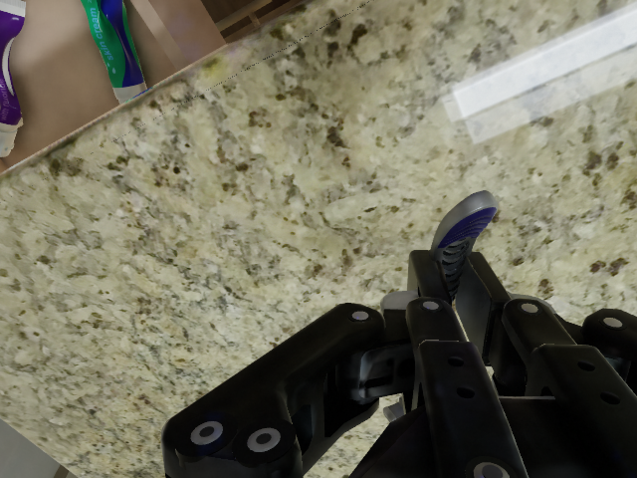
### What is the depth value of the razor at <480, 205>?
Roughly 12.9 cm.

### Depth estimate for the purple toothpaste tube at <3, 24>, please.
Roughly 37.8 cm.

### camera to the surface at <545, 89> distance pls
Roughly 23.5 cm.

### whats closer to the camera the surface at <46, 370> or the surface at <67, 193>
The surface at <67, 193>.

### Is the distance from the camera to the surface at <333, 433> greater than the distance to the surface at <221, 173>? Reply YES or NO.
NO.

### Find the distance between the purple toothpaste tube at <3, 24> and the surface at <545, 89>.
Roughly 38.7 cm.

